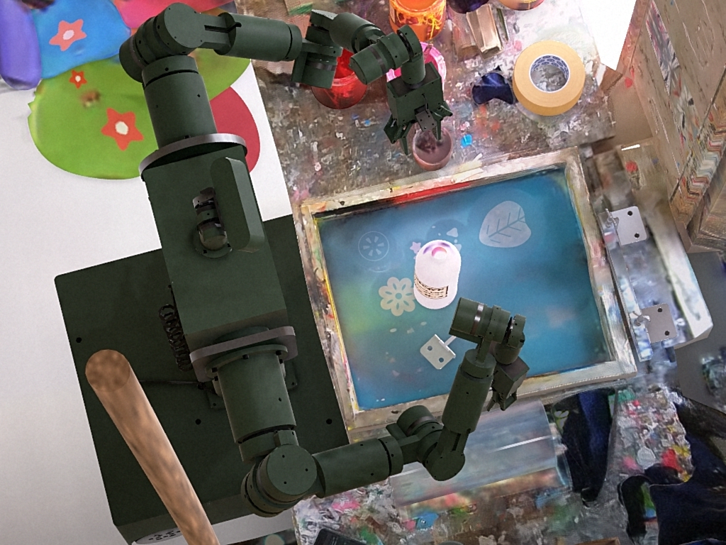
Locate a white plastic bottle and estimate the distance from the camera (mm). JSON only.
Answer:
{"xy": [429, 277], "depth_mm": 4122}

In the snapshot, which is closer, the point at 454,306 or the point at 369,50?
the point at 369,50

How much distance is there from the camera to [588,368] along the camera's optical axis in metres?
4.252

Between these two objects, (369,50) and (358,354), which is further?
(358,354)

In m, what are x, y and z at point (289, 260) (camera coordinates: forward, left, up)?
(4.663, 0.151, 0.026)

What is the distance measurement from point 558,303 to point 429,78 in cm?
56.9

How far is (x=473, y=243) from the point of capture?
435.0 cm

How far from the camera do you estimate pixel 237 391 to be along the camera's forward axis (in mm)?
3775

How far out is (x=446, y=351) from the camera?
14.010ft

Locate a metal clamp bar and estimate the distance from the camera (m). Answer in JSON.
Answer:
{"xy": [616, 269], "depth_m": 4.291}

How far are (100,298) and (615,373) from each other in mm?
1096

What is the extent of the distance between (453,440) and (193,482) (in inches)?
32.57

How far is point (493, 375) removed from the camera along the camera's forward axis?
3.939 m

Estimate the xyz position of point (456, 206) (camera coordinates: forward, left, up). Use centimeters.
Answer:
(437.0, -18.2, 12.7)

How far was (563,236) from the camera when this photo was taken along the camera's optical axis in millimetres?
4353

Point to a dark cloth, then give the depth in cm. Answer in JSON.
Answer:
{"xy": [585, 433], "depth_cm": 424.1}

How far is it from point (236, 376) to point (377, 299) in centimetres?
60.5

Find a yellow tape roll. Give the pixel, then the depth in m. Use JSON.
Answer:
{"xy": [564, 97], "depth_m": 4.379}

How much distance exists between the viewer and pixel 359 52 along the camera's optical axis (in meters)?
3.865

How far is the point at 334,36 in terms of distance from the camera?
404.0cm
